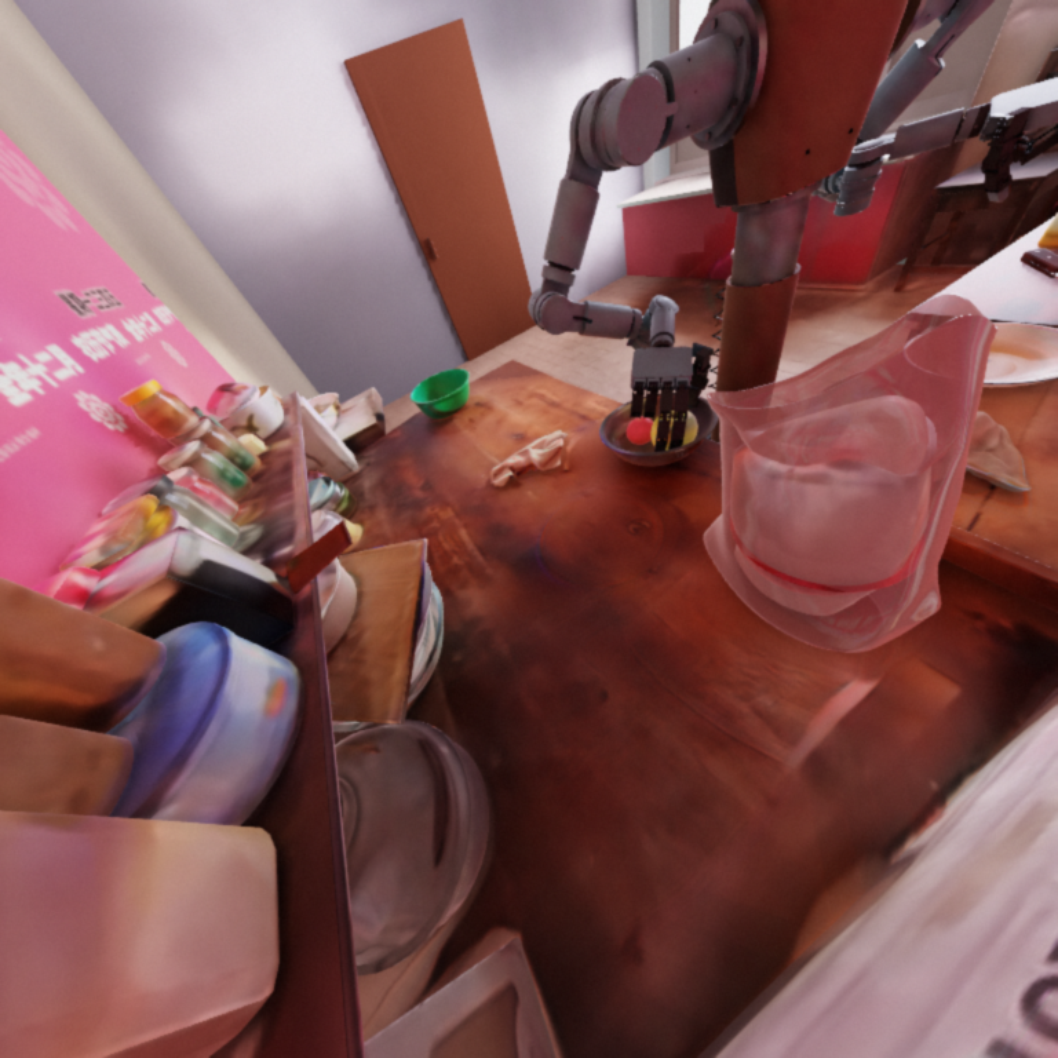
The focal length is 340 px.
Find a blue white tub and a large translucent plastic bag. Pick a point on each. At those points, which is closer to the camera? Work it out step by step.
Blue white tub: at (185, 722), depth ≈ 23.4 cm
Large translucent plastic bag: at (830, 460), depth ≈ 34.4 cm
Compare the depths: 23.4 < 34.4
Closer: blue white tub
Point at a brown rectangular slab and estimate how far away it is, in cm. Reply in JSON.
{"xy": [385, 588], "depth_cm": 50.3}
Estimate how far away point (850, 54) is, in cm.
57.0
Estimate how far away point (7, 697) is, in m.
0.21
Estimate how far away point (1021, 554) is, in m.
0.38
